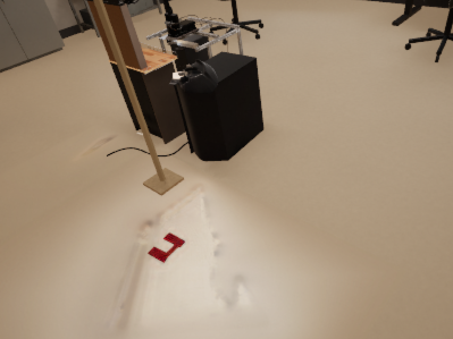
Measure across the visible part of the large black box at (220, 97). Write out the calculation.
Physical size ≈ 61.1 cm
Edge pixels: (211, 58), (235, 153)
Apparent size = √((235 − 211)² + (153 − 58)²) = 98 px
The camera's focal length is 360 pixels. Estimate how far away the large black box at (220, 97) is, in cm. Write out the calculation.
Distance from the camera = focal length × physical size / apparent size = 360 × 61.1 / 98 = 224.4 cm
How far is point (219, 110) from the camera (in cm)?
206.2
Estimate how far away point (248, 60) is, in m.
2.162
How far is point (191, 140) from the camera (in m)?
2.328
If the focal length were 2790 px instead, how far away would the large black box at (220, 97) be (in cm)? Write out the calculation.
Distance from the camera = focal length × physical size / apparent size = 2790 × 61.1 / 98 = 1739.5 cm
